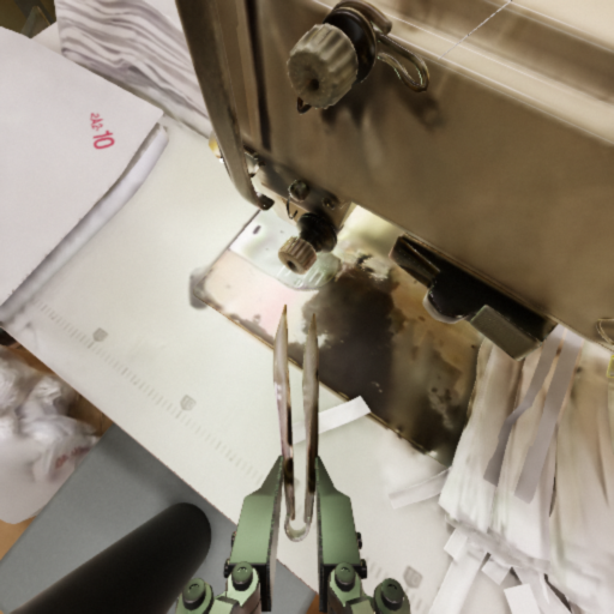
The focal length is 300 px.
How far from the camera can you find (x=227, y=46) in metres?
0.098

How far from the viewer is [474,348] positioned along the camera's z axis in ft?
0.833

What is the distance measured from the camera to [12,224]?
10.83 inches

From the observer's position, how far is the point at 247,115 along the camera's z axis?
0.117m

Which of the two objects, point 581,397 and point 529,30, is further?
point 581,397

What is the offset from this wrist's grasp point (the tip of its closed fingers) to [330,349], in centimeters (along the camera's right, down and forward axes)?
(2.4, -4.2, 9.8)

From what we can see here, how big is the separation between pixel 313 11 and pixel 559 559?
0.293 m

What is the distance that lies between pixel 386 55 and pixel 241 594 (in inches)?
5.66

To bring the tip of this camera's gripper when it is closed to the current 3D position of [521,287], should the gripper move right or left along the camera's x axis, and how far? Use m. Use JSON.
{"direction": "right", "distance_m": 0.077}

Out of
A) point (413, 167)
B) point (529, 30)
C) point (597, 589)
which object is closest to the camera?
point (529, 30)

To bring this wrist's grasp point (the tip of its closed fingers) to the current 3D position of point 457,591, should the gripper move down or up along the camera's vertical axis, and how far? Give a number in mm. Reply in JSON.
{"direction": "down", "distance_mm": 108}

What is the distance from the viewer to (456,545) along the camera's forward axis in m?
0.201

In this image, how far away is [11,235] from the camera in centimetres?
27.1

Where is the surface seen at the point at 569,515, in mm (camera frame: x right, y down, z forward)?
(157, 125, 181)

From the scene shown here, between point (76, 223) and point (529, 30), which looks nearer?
point (529, 30)

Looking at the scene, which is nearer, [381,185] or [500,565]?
[381,185]

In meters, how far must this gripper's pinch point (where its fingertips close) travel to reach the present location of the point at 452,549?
0.139

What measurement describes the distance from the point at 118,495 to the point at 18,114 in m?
0.693

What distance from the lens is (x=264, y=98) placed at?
106 mm

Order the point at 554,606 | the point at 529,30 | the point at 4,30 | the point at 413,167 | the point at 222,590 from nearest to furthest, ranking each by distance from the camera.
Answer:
the point at 529,30 < the point at 413,167 < the point at 554,606 < the point at 4,30 < the point at 222,590

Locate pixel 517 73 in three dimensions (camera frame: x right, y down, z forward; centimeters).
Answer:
(4.6, -5.1, 6.6)

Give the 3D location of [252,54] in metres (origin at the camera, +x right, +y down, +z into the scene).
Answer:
(-0.017, -0.080, 0.095)

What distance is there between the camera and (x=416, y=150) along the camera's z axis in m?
0.087

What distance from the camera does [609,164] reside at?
6.4 centimetres

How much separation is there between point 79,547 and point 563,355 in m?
0.882

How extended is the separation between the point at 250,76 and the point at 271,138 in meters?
0.021

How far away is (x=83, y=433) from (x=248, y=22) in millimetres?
1063
